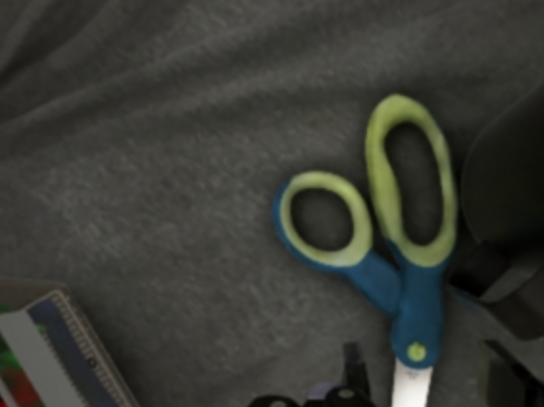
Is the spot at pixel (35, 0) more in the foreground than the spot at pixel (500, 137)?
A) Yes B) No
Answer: B
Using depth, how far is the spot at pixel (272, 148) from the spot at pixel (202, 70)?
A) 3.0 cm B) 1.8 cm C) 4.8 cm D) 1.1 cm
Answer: C
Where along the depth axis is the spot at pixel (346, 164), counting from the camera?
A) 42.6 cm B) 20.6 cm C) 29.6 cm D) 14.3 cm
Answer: B
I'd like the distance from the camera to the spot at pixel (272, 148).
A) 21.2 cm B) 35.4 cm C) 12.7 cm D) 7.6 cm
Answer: A
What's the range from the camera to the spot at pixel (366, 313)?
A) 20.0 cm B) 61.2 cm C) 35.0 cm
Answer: A
